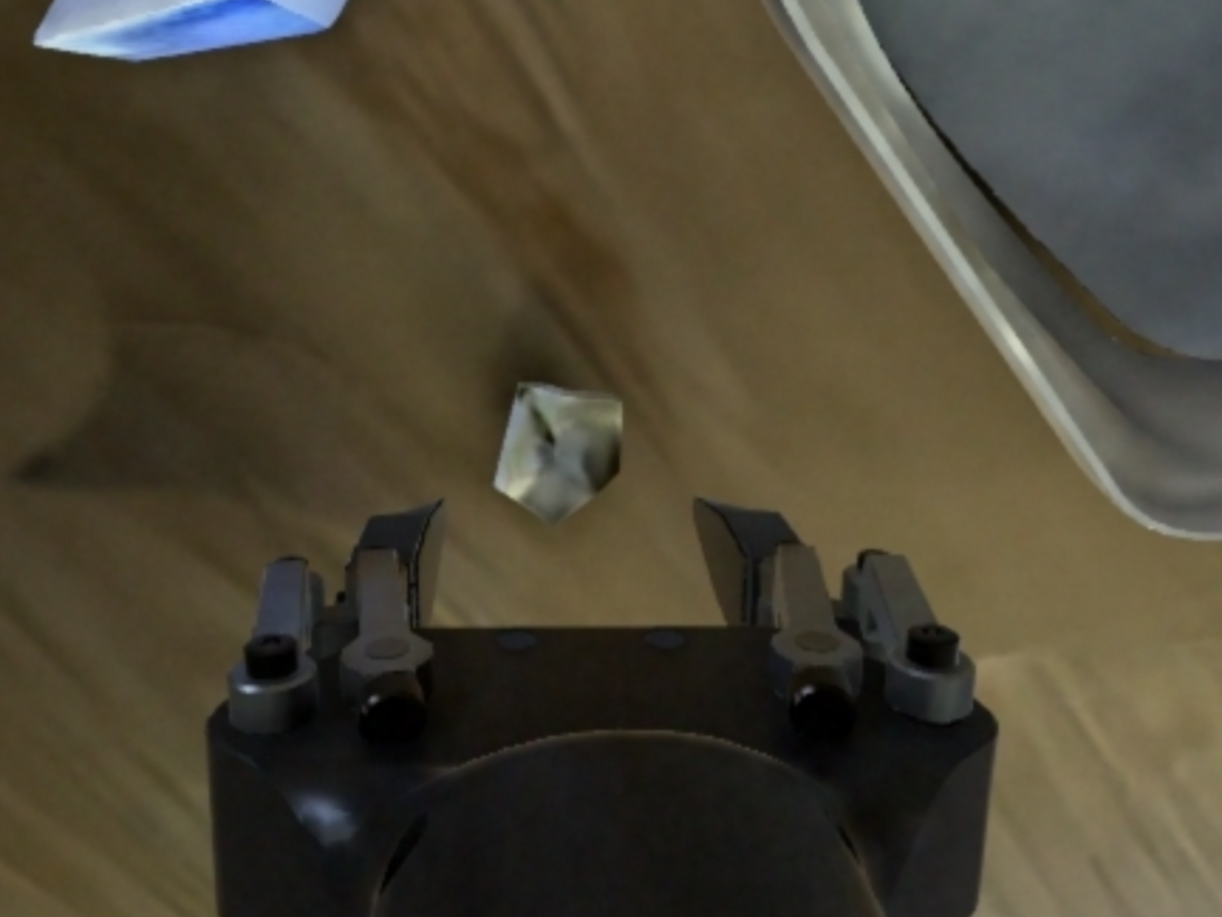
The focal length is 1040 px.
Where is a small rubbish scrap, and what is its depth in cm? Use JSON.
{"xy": [567, 451], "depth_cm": 28.0}
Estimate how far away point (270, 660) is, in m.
0.116
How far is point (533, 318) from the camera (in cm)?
29.4
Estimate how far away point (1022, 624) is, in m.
0.336
